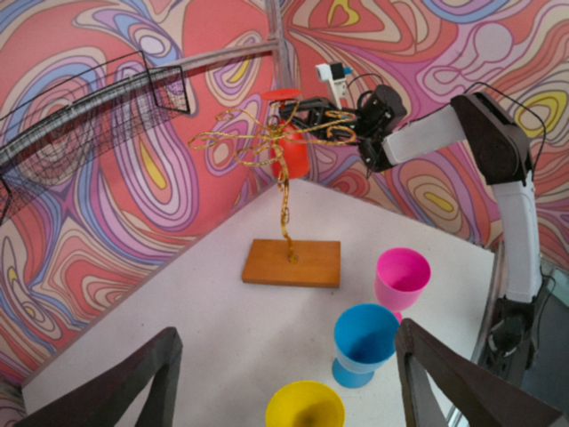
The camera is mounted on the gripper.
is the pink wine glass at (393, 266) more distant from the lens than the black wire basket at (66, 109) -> Yes.
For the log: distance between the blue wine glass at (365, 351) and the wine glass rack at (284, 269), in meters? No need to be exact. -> Just about 0.26 meters.
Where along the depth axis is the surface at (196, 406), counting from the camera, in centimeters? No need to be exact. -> Close to 34 centimeters.
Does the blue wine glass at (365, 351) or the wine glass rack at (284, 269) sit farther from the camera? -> Looks like the wine glass rack.
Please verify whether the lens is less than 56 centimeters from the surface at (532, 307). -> Yes.
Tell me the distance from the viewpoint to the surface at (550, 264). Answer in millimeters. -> It's about 415 millimeters away.
